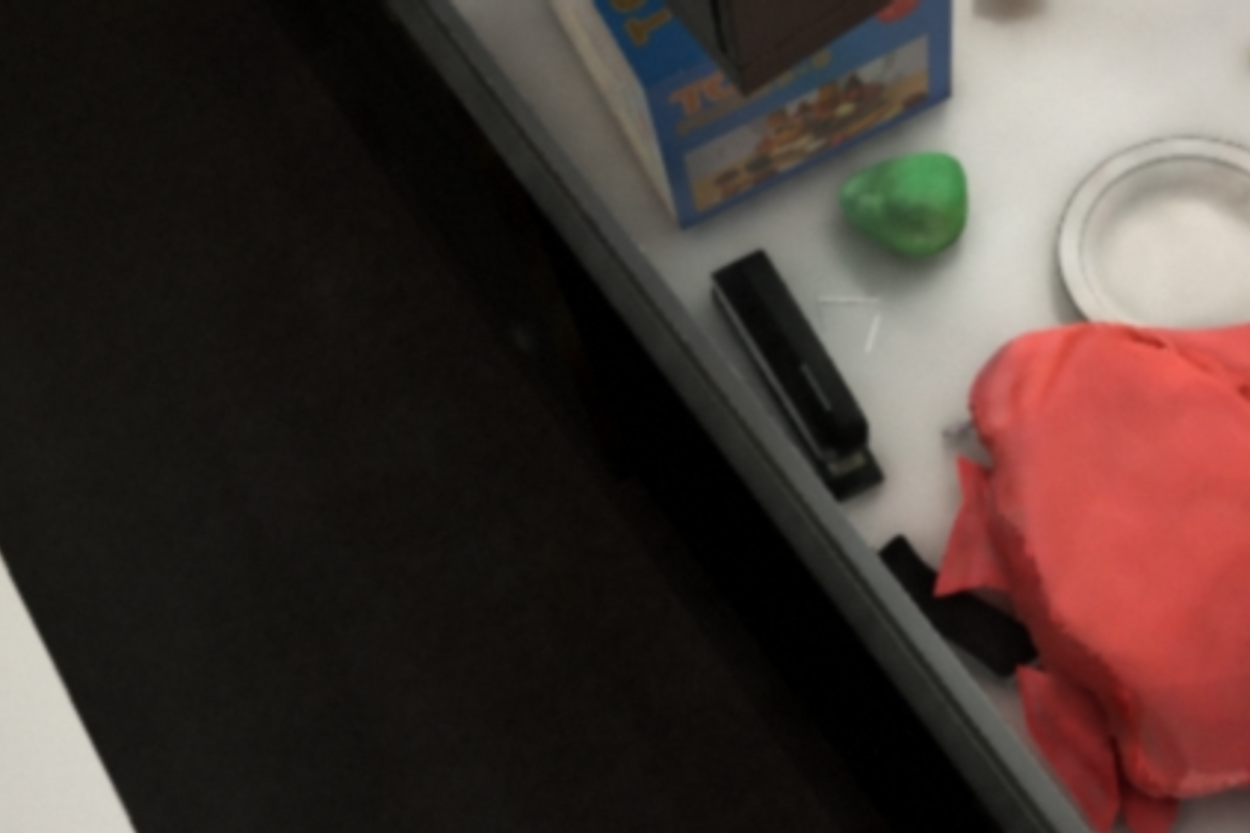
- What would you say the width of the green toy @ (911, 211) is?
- about 0.079 meters
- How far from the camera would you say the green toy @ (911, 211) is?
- about 1.070 meters
